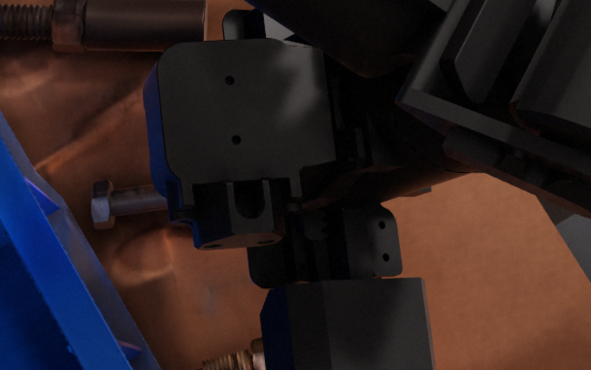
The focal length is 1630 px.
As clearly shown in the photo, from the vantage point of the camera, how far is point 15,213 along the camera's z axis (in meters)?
0.549

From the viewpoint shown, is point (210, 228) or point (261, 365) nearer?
point (210, 228)

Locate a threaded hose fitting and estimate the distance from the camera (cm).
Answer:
(227, 369), 66.0 cm

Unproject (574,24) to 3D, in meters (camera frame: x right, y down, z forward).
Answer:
(0.074, -0.043, 0.440)

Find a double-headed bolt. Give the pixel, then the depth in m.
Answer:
(135, 200), 0.677 m

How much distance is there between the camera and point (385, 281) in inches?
22.73

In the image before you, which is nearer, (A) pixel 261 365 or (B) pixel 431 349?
(B) pixel 431 349

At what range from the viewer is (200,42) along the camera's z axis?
0.534m

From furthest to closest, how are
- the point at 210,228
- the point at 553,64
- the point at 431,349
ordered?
1. the point at 431,349
2. the point at 210,228
3. the point at 553,64

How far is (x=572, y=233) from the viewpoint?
68.5 centimetres

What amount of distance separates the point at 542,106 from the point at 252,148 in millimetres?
126

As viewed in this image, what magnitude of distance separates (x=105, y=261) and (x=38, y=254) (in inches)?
5.59

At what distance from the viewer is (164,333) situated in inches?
26.85

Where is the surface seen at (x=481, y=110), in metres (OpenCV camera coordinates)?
(0.056, -0.022, 0.493)

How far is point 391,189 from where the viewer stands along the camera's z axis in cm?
55.5

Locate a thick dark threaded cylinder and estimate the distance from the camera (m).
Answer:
(148, 16), 0.680 m

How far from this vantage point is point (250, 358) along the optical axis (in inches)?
26.73

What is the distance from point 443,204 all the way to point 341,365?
14.7cm

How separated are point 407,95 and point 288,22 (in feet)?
0.147

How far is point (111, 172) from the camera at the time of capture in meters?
0.694
